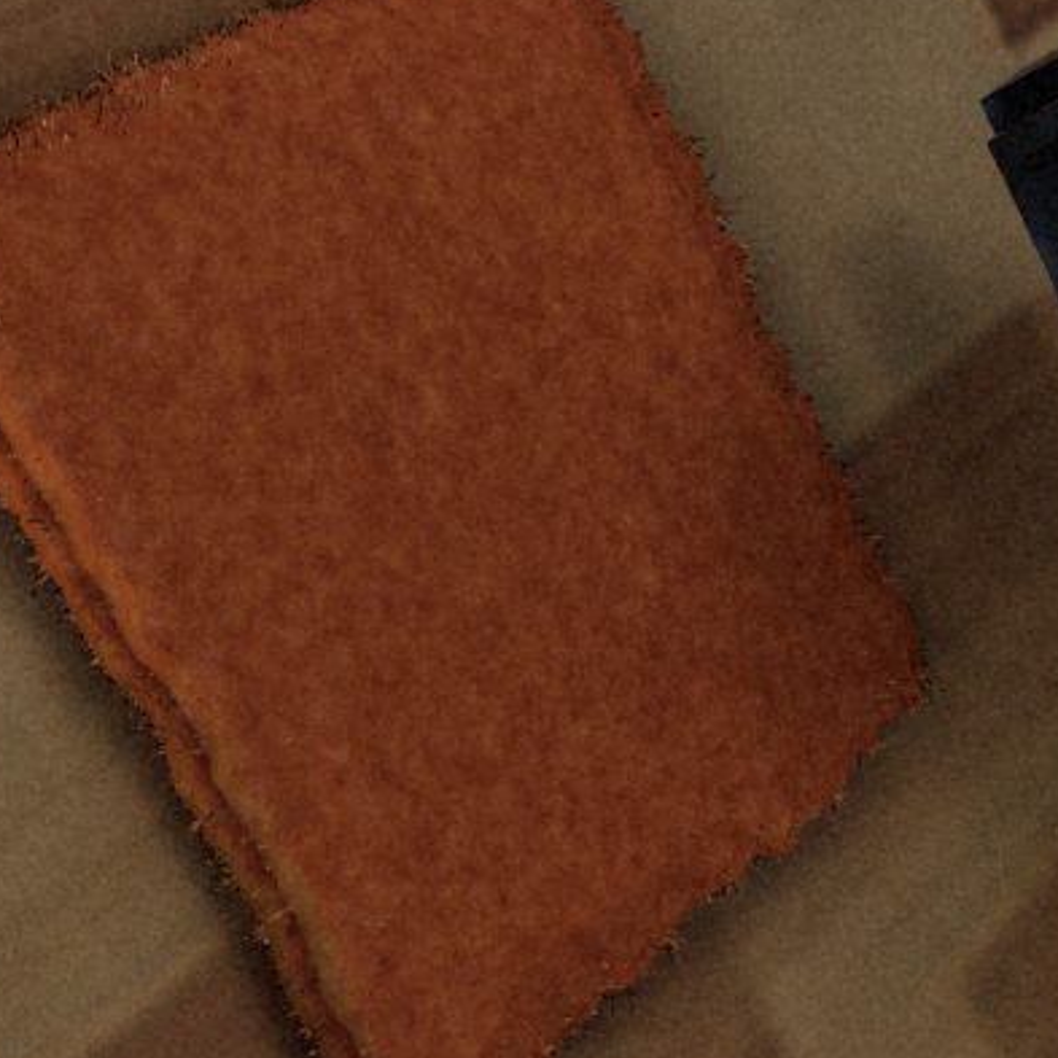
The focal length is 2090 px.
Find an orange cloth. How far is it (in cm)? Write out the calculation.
Location: (580, 467)
Edge pixels: (183, 49), (693, 922)
Span in the image = sqrt((693 - 183)^2 + (922 - 49)^2) = 1011 px
Actual span ≈ 10.2 cm
Depth = focal length * actual span / span in the image = 2090 * 10.2 / 1011 = 21.1 cm
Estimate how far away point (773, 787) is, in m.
0.223
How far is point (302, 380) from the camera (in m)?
0.199
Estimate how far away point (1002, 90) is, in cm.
24.9
